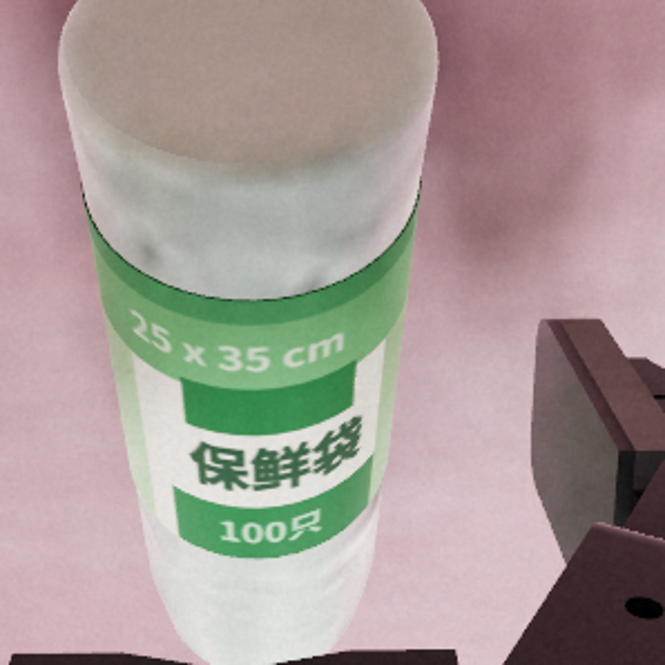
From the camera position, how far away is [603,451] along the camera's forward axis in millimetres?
123

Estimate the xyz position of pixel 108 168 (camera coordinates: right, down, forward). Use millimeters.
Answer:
(-20, -14, 108)

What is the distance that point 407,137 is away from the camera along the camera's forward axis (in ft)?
0.358

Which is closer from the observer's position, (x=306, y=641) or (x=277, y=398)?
(x=277, y=398)

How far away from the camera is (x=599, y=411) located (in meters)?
0.125

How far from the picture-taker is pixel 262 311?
0.118 meters

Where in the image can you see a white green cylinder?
(295, 311)

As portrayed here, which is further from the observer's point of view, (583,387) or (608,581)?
(583,387)

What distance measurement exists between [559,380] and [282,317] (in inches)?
1.50

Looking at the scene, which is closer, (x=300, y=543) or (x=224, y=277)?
(x=224, y=277)

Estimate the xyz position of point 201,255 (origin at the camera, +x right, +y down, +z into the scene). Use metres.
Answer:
(-0.012, -0.007, 0.112)

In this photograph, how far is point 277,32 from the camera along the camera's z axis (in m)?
0.111

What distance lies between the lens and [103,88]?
0.106 m

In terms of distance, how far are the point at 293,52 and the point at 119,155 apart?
1.8 centimetres

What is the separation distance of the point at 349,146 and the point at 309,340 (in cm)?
2.6

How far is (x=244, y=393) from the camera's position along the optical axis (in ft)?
0.424

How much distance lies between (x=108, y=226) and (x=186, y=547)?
5.9cm

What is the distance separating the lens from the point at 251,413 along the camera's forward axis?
0.132 m
